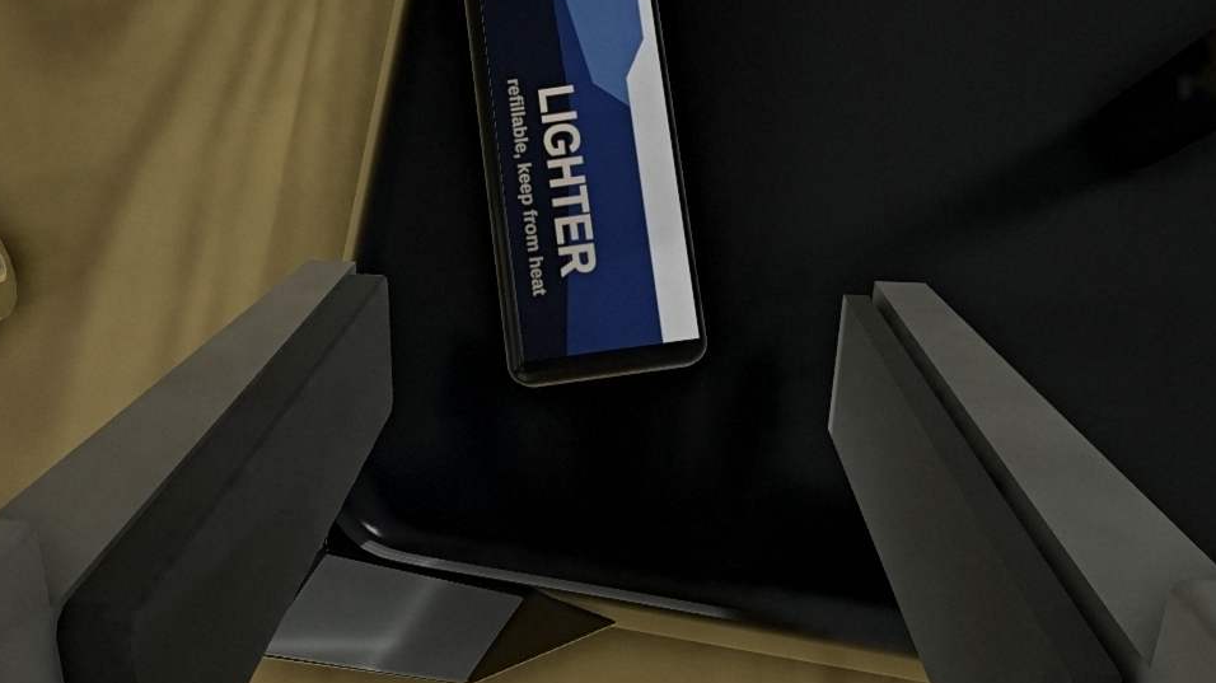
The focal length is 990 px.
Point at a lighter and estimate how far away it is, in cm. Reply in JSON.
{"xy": [587, 57], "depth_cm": 10.9}
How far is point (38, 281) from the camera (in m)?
0.142
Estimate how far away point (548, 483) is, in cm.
11.4
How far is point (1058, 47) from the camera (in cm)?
11.8
